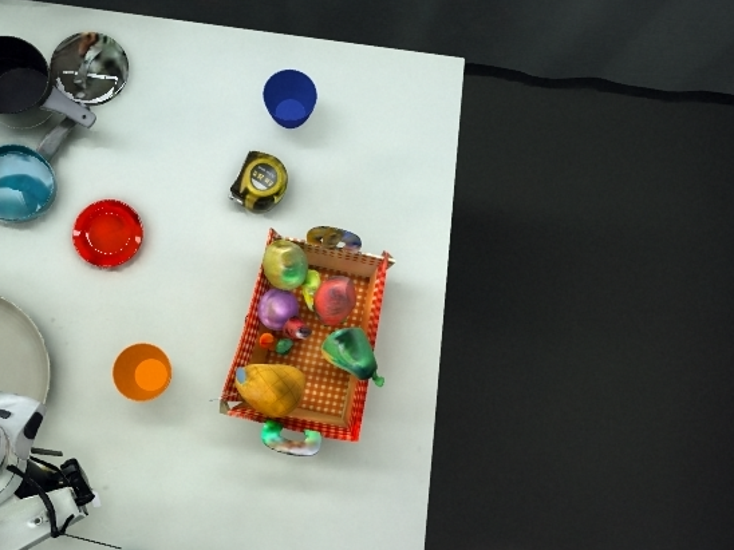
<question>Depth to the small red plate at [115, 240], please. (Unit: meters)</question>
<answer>1.26 meters</answer>
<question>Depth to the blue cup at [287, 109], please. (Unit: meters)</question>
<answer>1.31 meters</answer>
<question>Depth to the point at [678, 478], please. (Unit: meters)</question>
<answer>2.05 meters</answer>
